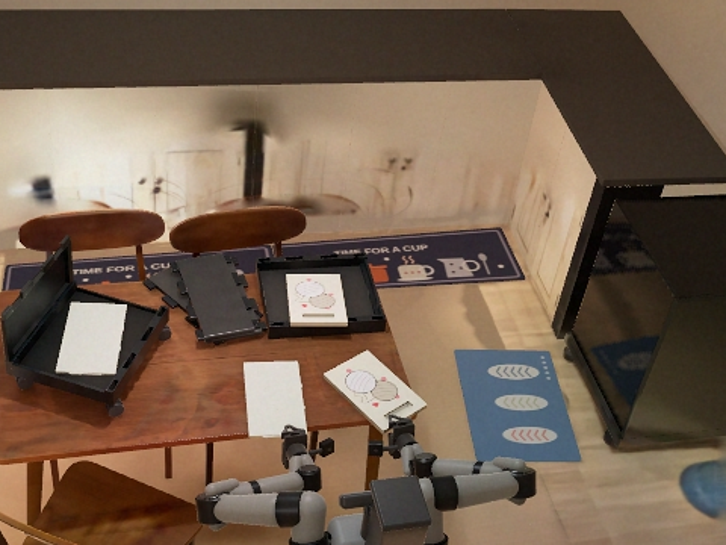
Question: For the white panel near <282, 385> and the blue mat near <493, 395>, whose distance to the camera is larger?
1. the white panel
2. the blue mat
Answer: 2

Question: What's the distance to the chair near <88, 223> from the camera position?
1. 22.7 feet
2. 11.6 feet
3. 6.0 feet
Answer: 2

Question: Less than 4 feet between the lens and the black base tray near <44, 351>?
1. No
2. Yes
Answer: 1

Question: distance camera the spot at <626, 289>
1. 18.5 feet
2. 13.1 feet
3. 26.2 feet
4. 37.0 feet
Answer: 2

Question: For the spot at <719, 252> and the spot at <333, 395>, how much farther from the camera is the first?
1. 7.5 feet
2. 4.0 feet
3. 2.2 feet
Answer: 3

Question: Give me the range from the camera to the spot at <661, 218>.
1. 2.8 feet
2. 13.1 feet
3. 4.7 feet
4. 7.9 feet
Answer: 2

Question: Estimate depth: the spot at <363, 374>.
1. 5.2 feet
2. 10.7 feet
Answer: 2

